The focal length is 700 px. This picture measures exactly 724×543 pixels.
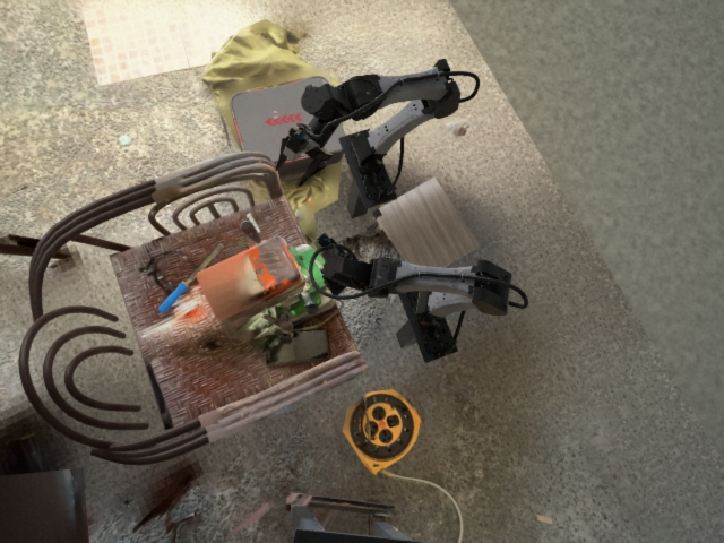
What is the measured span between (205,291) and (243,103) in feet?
3.088

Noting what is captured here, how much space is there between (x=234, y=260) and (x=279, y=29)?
1.229 meters

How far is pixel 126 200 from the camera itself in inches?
65.37

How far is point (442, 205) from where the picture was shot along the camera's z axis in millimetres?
2190

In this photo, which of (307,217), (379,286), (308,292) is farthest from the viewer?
(307,217)

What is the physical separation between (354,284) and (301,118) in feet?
2.930

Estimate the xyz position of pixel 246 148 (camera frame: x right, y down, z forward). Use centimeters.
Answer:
(-37.0, -39.2, 223.3)

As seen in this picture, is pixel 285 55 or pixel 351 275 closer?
pixel 351 275

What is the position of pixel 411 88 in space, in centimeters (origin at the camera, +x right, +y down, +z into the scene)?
(11.0, -41.0, 157.0)

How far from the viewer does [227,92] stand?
238.8 cm

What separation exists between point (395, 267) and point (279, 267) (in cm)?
25.8

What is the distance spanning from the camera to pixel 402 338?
2176 millimetres

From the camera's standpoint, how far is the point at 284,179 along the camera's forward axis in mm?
2332

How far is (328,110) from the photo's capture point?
150.0 centimetres

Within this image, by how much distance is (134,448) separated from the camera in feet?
4.889

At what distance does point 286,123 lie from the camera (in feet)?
7.442

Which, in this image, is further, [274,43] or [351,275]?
[274,43]
